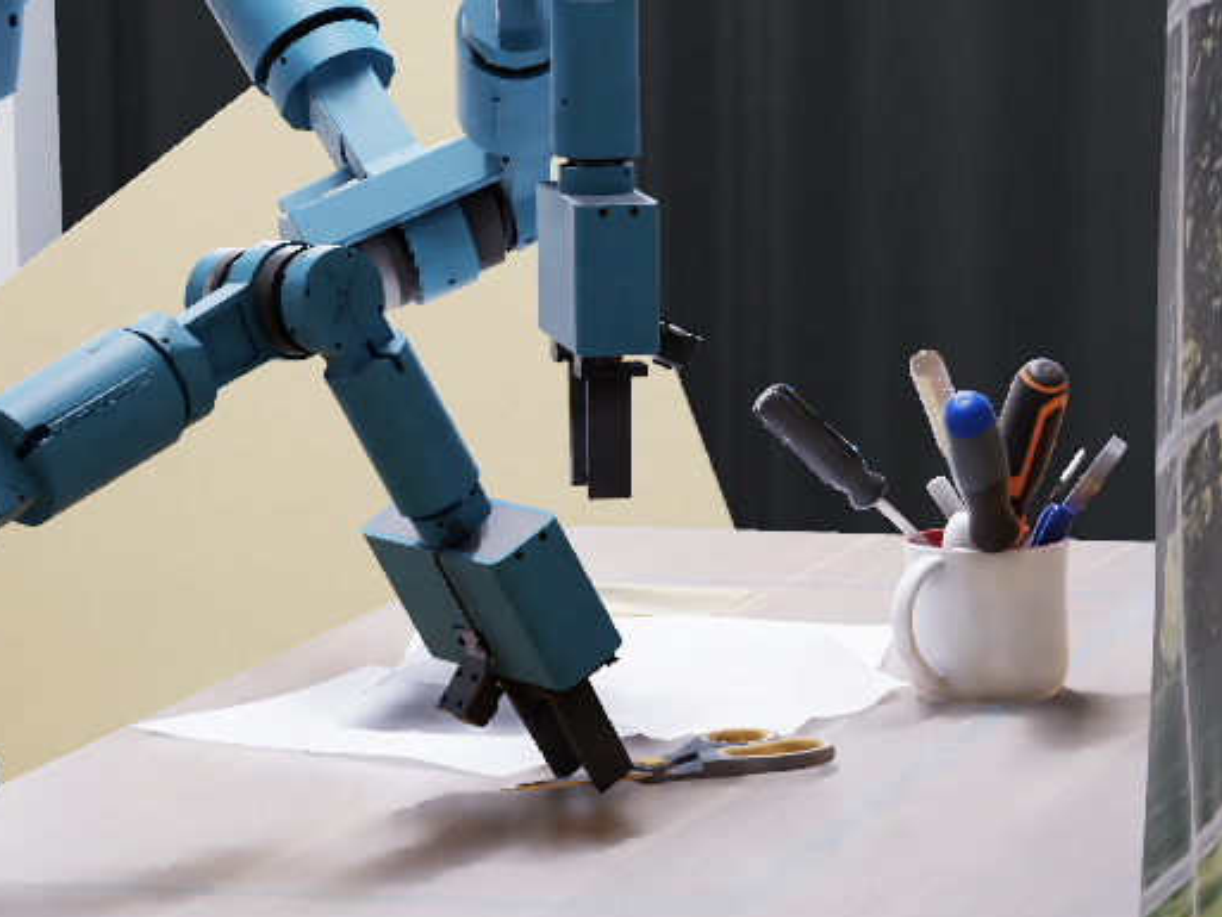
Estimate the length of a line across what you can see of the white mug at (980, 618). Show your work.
Actual span ≈ 8.8 cm
Endpoints: (980, 553), (980, 705)
Apparent span = 705 - 553 = 152 px
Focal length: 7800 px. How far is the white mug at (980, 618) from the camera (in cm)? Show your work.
Distance = focal length × actual span / apparent span = 7800 × 8.8 / 152 = 451.6 cm
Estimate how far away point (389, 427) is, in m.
4.045
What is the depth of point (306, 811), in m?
4.117
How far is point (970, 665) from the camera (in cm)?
441.3
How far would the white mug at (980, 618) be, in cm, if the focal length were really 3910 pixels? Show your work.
Distance = focal length × actual span / apparent span = 3910 × 8.8 / 152 = 226.4 cm
